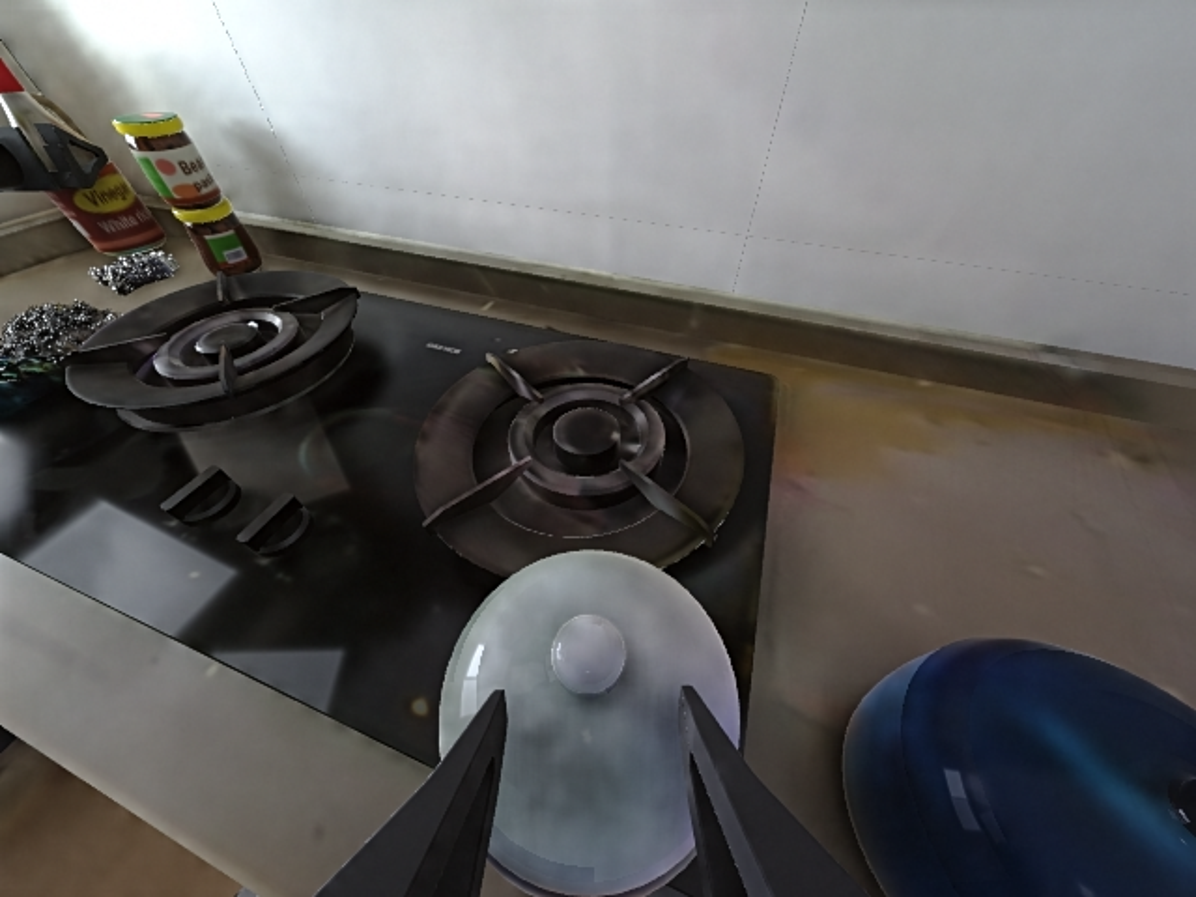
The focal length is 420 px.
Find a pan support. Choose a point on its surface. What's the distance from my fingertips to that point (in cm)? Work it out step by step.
Where the fingertips would meet: at (591, 703), depth ≈ 11.8 cm
Pan support: at (709, 447), depth ≈ 32.1 cm
Ahead = object depth - fingertip depth = 32.1 - 11.8 = 20.3 cm
Right of the fingertips ≈ 8.8 cm
Down from the fingertips ≈ -7.3 cm
Total distance = sqrt(ahead^2 + right^2 + down^2) = sqrt(20.3^2 + 8.8^2 + (-7.3)^2) = 23.3 cm
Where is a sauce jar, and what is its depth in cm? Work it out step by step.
Location: (191, 200)
Edge pixels: (170, 205), (213, 177)
Apparent size = sqrt((213 - 170)^2 + (205 - 177)^2) = 51 px
True size ≈ 6.3 cm
Depth = focal length * true size / apparent size = 420 * 6.3 / 51 = 51.9 cm
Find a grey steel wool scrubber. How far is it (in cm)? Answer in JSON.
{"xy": [141, 268], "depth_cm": 58.9}
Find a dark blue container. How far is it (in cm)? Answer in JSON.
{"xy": [875, 768], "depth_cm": 18.2}
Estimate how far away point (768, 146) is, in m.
0.371
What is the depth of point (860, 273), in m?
0.416
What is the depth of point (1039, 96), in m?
0.299
